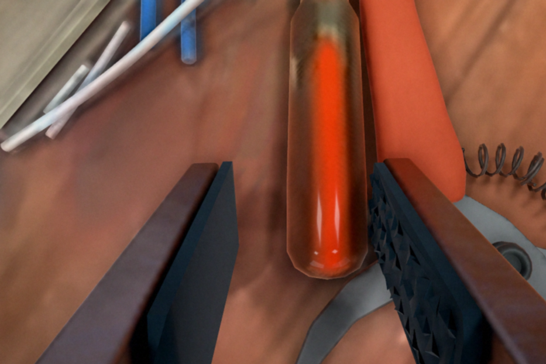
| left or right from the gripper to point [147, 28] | left |
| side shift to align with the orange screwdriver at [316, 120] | 0.3 centimeters to the right |
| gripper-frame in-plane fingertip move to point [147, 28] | 4.0 centimeters to the left, 3.5 centimeters up |
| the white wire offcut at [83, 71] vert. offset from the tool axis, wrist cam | 2.5 centimeters up |
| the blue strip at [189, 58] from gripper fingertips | 5.0 centimeters |
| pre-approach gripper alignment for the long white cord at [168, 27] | 3.1 centimeters to the left, 3.6 centimeters up |
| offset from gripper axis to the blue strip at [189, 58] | 2.8 centimeters to the left, 2.8 centimeters up |
